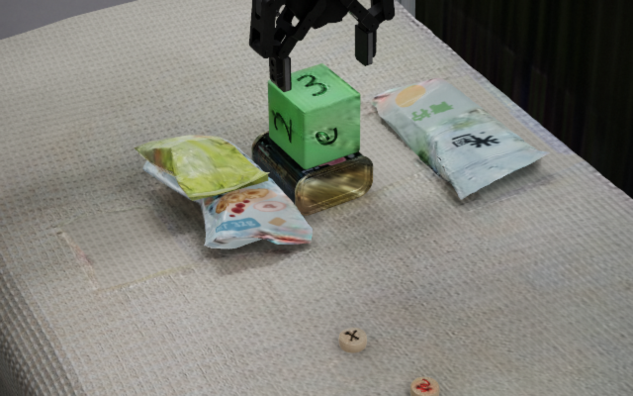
<question>How far does the small wooden disc at column 354, row 341 lie from the point of view of this shot?
A) 3.0 feet B) 4.4 feet</question>
<answer>B</answer>
<question>Find the distance between the white snack bag at column 445, row 145 and the camera.
A) 8.8 feet B) 2.9 feet C) 5.1 feet D) 1.7 feet</question>
<answer>C</answer>
<question>Across, is the small wooden disc at column 354, row 341 bigger than 0.04 feet?
A) Yes B) No</question>
<answer>A</answer>
